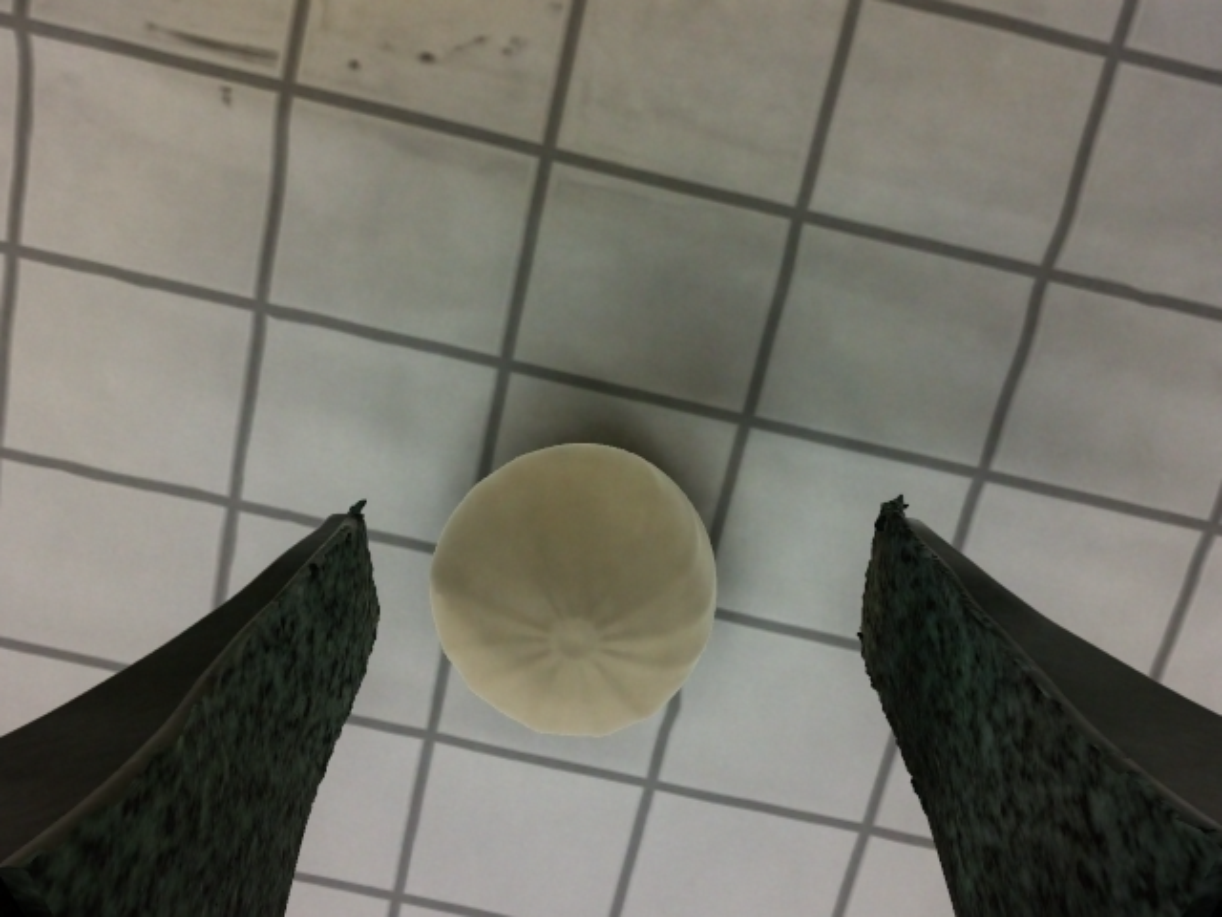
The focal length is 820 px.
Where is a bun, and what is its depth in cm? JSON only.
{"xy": [585, 556], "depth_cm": 12.5}
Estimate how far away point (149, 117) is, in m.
0.15
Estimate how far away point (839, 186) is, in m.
0.15
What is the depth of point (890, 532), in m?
0.12
